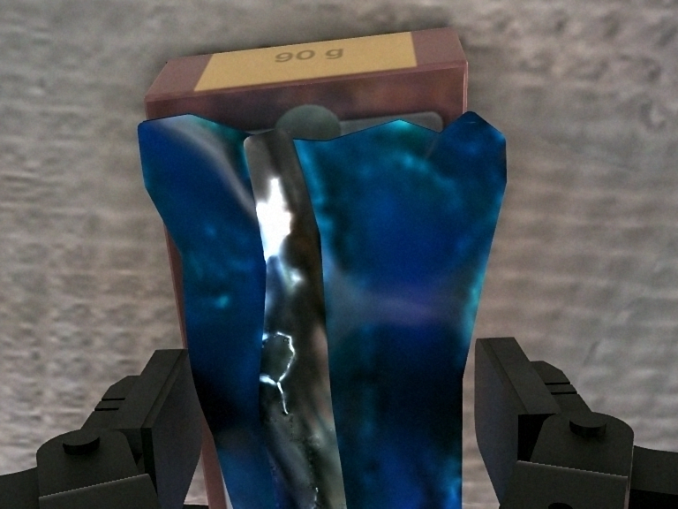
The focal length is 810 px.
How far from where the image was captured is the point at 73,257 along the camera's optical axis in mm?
188

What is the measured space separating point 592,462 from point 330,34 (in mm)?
99

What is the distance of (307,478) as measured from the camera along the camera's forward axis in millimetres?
140

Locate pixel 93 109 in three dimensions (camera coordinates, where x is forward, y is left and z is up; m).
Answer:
(0.171, 0.051, 0.030)

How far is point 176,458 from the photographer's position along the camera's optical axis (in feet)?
0.44

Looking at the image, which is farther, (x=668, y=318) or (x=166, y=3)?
(x=668, y=318)

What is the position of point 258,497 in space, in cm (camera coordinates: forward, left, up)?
(15.3, 1.5, -4.5)

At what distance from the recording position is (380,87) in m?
0.14

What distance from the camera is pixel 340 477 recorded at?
140mm

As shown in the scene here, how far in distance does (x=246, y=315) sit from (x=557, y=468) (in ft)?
0.19

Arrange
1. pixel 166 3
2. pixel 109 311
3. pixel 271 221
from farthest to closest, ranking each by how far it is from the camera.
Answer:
pixel 109 311, pixel 166 3, pixel 271 221

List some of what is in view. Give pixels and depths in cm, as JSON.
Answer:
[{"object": "blue plastic packet", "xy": [281, 322], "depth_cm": 13.0}]

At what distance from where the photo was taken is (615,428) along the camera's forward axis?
0.11m

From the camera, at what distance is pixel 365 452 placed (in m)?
0.14

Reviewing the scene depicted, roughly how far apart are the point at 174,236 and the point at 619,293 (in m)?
0.11

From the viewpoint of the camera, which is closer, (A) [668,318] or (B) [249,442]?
(B) [249,442]

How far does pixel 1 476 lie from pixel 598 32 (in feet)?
0.45

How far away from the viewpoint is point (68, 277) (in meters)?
0.19
